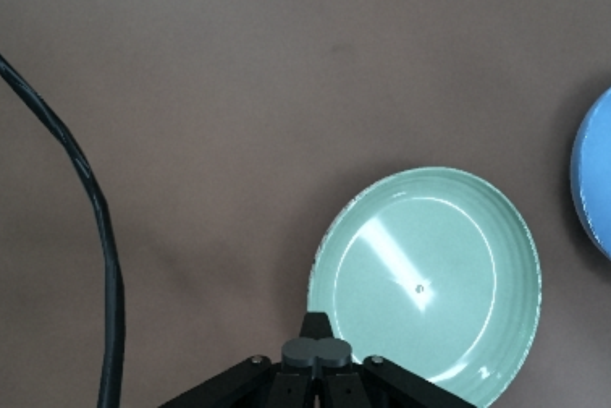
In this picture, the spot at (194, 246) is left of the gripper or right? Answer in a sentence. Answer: Relative to the end effector, the spot at (194, 246) falls on the left.
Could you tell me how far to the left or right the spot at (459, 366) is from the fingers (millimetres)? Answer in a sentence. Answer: In the left-right direction, the spot at (459, 366) is displaced from the claw by 123 mm right.
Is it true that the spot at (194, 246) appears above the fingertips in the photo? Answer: Yes.
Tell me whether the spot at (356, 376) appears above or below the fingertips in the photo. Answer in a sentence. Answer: In the photo, the spot at (356, 376) is below the fingertips.
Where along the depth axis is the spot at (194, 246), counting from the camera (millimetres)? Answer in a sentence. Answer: The distance between the lens and the spot at (194, 246) is 246 mm.
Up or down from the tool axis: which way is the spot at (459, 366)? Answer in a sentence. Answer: To aim directly at the spot at (459, 366), the end effector must shift, in its own frame, down.
